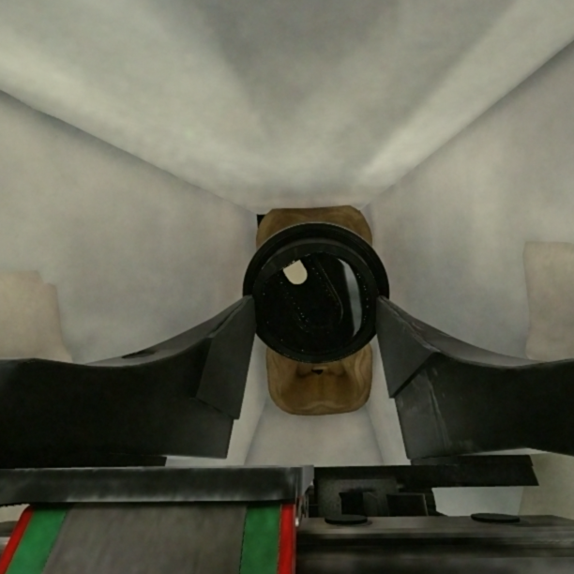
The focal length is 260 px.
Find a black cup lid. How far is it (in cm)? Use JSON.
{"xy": [331, 253], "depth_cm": 13.5}
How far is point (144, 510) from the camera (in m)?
0.028
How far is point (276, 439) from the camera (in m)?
0.237
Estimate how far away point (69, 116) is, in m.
0.061
